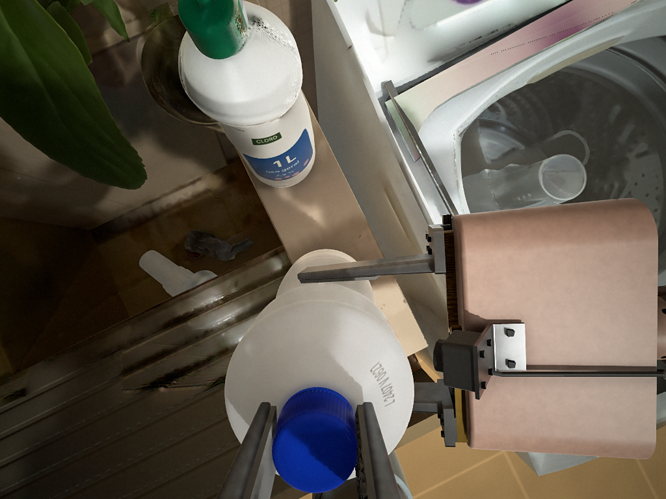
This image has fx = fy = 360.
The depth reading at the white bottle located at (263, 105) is 0.21 meters.
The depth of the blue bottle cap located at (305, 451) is 0.13 meters.
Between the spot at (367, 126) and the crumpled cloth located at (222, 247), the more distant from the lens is the crumpled cloth located at (222, 247).
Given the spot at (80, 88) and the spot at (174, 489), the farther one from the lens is the spot at (174, 489).
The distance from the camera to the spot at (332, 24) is 0.40 meters.
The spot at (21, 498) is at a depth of 0.45 meters.
